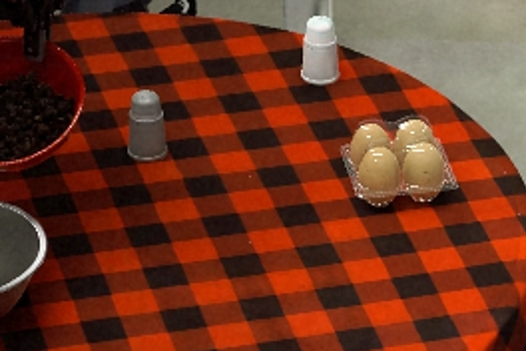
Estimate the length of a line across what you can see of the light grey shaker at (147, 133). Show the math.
Real size ≈ 7.9 cm
Endpoints: (147, 90), (147, 161)
Apparent size = 161 - 90 = 71 px
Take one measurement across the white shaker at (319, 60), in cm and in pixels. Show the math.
Real size ≈ 8.0 cm
Endpoints: (319, 15), (319, 85)
Apparent size = 85 - 15 = 70 px
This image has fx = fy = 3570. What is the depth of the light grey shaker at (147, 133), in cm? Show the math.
Depth = focal length * real size / apparent size = 3570 * 7.9 / 71 = 397.2 cm
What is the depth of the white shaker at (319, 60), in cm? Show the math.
Depth = focal length * real size / apparent size = 3570 * 8.0 / 70 = 408.0 cm
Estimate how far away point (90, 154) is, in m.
3.865
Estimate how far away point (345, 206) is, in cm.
380.1
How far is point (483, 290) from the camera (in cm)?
368.1
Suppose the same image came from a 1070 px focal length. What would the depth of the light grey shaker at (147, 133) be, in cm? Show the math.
Depth = focal length * real size / apparent size = 1070 * 7.9 / 71 = 119.1 cm
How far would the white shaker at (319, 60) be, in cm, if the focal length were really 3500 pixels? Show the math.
Depth = focal length * real size / apparent size = 3500 * 8.0 / 70 = 400.0 cm
